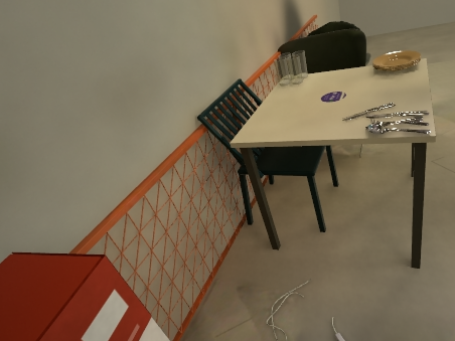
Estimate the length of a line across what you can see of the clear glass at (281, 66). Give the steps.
Real size: about 16.5 cm
Edge pixels: (279, 57), (285, 85)
Apparent size = sqrt((285 - 279)^2 + (85 - 57)^2) = 29 px
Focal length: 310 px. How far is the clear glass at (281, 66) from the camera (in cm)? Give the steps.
Distance = focal length * real size / apparent size = 310 * 16.5 / 29 = 176.4 cm
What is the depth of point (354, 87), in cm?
155.7
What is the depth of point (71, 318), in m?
0.543
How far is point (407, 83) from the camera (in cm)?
143.2
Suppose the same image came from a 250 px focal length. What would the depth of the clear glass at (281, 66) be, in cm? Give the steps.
Distance = focal length * real size / apparent size = 250 * 16.5 / 29 = 142.2 cm
